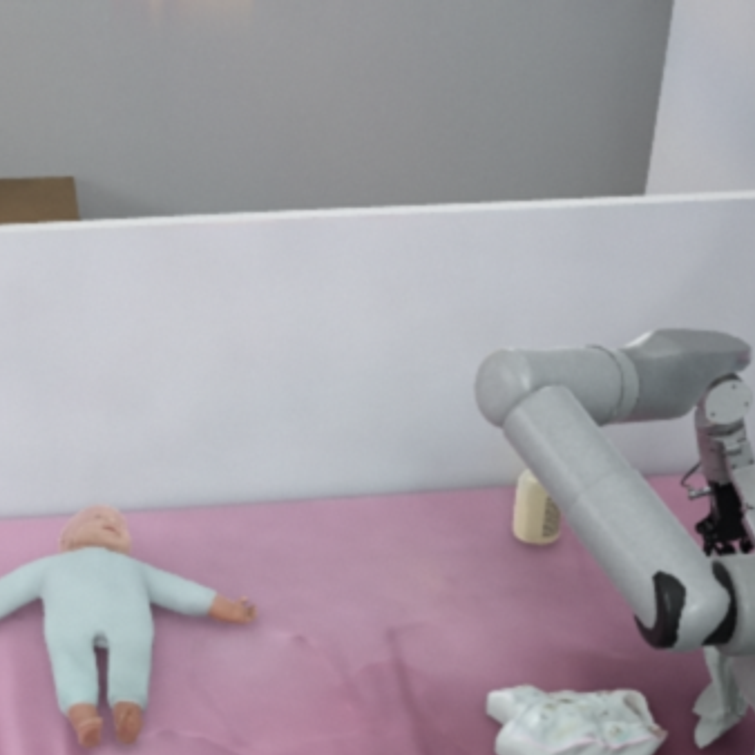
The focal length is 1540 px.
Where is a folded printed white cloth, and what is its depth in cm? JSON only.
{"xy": [541, 731], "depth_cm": 200.1}
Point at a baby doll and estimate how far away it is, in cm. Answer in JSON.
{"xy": [106, 577], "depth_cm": 225.2}
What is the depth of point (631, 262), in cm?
250.1
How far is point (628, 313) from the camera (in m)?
2.542
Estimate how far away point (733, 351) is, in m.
1.792
